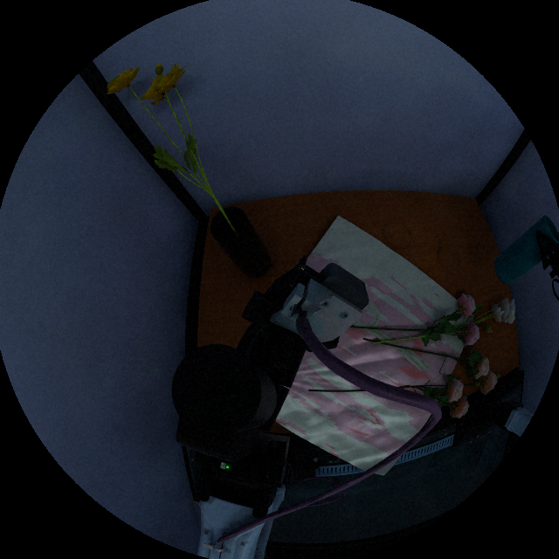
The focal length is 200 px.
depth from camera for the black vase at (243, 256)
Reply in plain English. Roughly 16.3 inches from the viewpoint.
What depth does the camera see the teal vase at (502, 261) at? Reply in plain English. Approximately 10.6 inches.
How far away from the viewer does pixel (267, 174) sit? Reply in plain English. Pixel (267, 174) sits about 21.7 inches away.
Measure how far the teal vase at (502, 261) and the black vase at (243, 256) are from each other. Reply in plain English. I'd say 25.9 inches.
